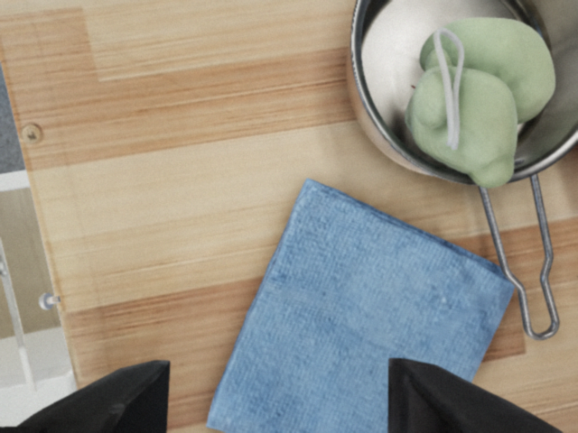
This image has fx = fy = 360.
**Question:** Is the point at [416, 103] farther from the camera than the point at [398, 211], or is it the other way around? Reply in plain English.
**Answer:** For the point at [416, 103] versus the point at [398, 211], the deeper object is the point at [398, 211].

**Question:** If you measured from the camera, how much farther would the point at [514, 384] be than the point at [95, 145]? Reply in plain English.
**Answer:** The difference in camera distance, the point at [514, 384] minus the point at [95, 145], is 23 millimetres.

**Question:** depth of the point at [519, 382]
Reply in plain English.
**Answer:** The distance between the lens and the point at [519, 382] is 174 millimetres.

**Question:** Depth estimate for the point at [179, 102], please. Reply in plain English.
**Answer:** The point at [179, 102] lies at roughly 152 millimetres from the camera.

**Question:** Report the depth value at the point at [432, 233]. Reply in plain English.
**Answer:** The distance from the camera to the point at [432, 233] comes out to 165 millimetres.

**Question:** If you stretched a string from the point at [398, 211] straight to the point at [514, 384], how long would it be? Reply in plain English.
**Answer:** The segment joining the point at [398, 211] and the point at [514, 384] has a length of 102 millimetres.

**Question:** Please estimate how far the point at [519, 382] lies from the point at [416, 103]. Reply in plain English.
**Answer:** The real-world distance between the point at [519, 382] and the point at [416, 103] is approximately 148 millimetres.

